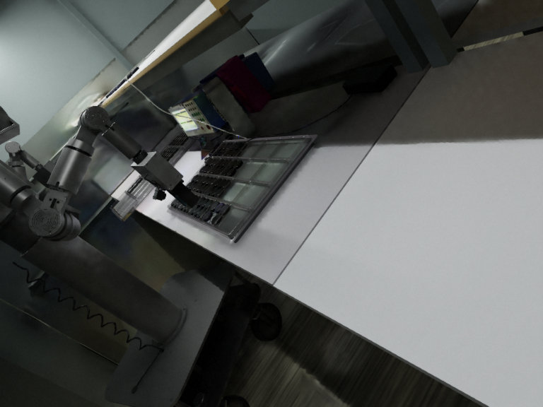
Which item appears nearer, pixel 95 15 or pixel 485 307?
pixel 485 307

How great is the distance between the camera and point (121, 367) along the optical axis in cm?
162.8

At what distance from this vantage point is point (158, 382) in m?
1.385

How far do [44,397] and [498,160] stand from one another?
5.899ft

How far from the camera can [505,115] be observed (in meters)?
0.555

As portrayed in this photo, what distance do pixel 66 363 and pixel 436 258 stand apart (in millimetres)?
1908

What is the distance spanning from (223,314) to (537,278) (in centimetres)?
145.4

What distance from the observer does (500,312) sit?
380 millimetres

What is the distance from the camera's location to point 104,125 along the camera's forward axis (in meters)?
0.868

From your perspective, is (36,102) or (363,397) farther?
(36,102)

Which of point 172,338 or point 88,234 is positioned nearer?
point 172,338

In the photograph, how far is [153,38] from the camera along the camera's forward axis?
223.1 cm

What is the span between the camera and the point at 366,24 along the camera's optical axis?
1.233m

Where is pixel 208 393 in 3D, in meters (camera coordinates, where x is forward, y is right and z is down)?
(1.409, -0.226, 0.687)

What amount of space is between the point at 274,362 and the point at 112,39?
185.2 cm

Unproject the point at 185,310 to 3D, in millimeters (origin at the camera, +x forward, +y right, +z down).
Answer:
(1573, -347, 432)

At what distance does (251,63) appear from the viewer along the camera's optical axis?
1415mm
